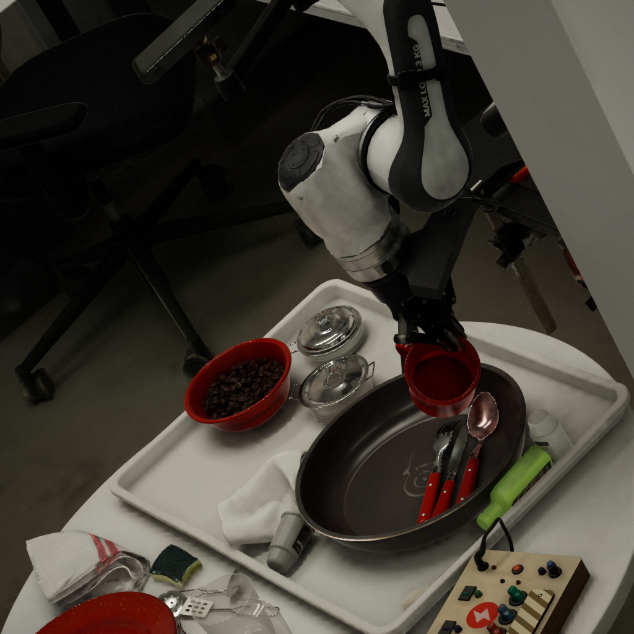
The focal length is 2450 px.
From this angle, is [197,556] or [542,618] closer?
[542,618]

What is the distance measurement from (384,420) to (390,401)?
1.00 inches

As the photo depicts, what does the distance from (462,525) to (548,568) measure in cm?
18.8

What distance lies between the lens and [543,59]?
1.258m

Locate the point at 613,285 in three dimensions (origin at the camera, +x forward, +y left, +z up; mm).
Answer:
(1377, -167, 18)

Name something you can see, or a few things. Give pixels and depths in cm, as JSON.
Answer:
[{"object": "red bowl", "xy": [232, 423], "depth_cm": 328.1}, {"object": "lidded metal cookware", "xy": [329, 327], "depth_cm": 335.1}, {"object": "black chair", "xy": [94, 122], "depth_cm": 471.6}, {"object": "red handled utensil", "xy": [487, 421], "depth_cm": 307.7}]

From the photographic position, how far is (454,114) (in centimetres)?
269.8

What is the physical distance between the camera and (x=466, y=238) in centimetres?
483.1

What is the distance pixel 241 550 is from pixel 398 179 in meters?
0.645

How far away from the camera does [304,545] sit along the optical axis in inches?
120.04

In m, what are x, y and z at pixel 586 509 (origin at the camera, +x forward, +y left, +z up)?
(2.887, -0.318, -0.227)

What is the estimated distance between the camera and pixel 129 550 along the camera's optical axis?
3.173m

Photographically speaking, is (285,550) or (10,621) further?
(10,621)

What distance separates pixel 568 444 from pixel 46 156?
192.0cm

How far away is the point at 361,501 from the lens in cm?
307.7

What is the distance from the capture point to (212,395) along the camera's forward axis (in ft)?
11.047

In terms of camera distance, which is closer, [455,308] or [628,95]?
[628,95]

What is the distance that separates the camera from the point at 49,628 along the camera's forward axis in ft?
10.327
